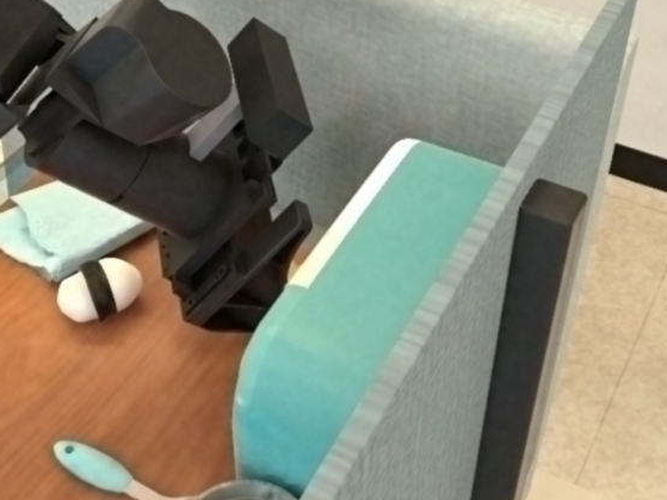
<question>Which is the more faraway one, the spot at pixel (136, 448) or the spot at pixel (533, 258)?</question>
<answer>spot at pixel (136, 448)</answer>
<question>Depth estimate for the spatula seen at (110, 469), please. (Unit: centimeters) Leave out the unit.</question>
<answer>64.7</answer>
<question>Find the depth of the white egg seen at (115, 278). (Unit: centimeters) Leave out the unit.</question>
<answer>72.2</answer>
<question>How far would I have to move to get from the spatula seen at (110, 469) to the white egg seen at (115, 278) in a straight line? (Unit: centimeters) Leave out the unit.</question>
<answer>13.2</answer>
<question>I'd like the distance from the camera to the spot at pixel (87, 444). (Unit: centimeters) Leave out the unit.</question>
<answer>66.9</answer>
